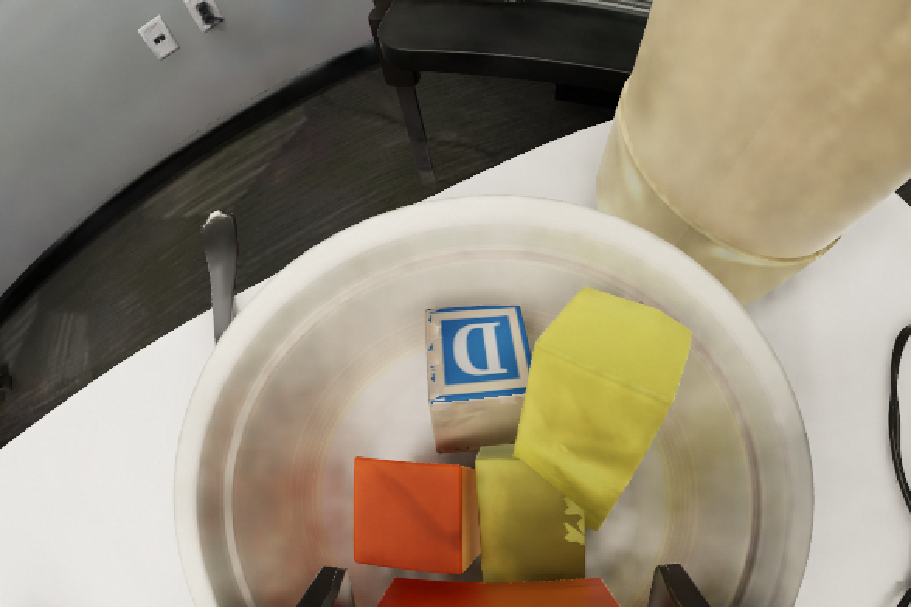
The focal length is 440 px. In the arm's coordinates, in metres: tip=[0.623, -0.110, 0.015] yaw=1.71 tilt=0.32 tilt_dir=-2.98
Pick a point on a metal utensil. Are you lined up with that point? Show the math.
Metal utensil: pixel (224, 239)
Where the gripper would land: (501, 578)
Offset right in the picture: about -0.128 m
Offset up in the picture: about 0.120 m
Picture right, in the arm's axes = (cos(yaw), sin(yaw)) = (cos(1.71), sin(1.71)) = (-0.139, 0.990)
Picture up, in the arm's axes = (-sin(yaw), cos(yaw)) = (-0.990, -0.139)
Move = offset right * picture right + offset up * picture up = -0.128 * (-0.139, 0.990) + 0.120 * (-0.990, -0.139) = (-0.101, -0.143) m
Goal = tip + move = (0.623, -0.110) + (-0.101, -0.143) = (0.522, -0.253) m
Distance to move = sqrt((-0.101)^2 + (-0.143)^2) = 0.175 m
Lined up (within 0.02 m)? 0.175 >= 0.02, so no
